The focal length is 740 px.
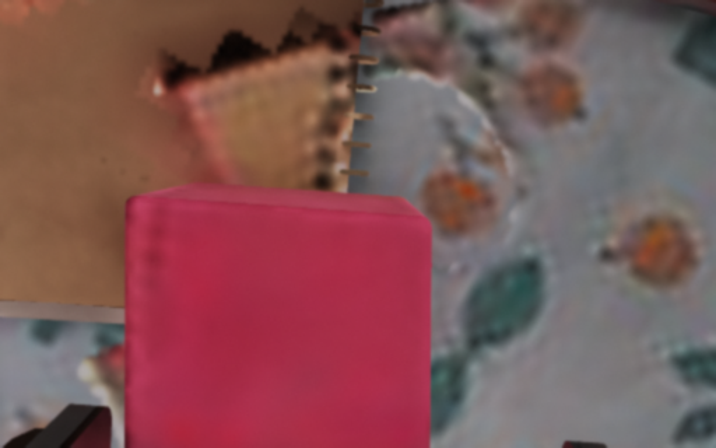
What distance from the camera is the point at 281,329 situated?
169mm

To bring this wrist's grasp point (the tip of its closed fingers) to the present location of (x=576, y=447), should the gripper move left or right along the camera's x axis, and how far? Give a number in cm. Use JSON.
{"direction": "right", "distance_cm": 4.4}

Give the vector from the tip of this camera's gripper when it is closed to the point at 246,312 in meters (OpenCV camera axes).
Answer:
(-0.021, -0.026, 0.022)

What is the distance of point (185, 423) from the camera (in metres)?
0.171

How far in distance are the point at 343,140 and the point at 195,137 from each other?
0.154 ft

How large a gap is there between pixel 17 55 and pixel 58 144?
0.098 feet

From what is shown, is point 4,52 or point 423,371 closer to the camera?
point 423,371

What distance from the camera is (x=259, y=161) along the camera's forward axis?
9.26 inches

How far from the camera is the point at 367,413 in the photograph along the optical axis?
0.564 ft

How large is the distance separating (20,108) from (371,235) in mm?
132

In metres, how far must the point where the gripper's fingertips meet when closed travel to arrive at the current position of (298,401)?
0.027

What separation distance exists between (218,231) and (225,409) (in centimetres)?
4.1

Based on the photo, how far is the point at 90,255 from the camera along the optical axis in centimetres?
23.7

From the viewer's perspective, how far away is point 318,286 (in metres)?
0.169

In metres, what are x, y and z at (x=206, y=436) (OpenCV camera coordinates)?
(-0.035, 0.049, 0.171)

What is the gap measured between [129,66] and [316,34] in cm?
5.9

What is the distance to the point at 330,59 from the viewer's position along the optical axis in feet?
0.763

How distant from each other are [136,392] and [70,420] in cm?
4.3

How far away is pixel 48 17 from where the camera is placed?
0.229m

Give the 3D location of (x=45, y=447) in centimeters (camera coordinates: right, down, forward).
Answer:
(-4.9, 3.5, 11.7)

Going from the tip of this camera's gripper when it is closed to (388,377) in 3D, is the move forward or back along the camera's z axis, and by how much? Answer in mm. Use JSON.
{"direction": "forward", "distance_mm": 24}

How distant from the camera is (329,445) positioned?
0.172 m

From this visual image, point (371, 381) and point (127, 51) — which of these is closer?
point (371, 381)

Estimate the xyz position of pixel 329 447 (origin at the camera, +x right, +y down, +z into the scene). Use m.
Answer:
(-0.007, 0.052, 0.172)

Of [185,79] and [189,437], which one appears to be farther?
[185,79]
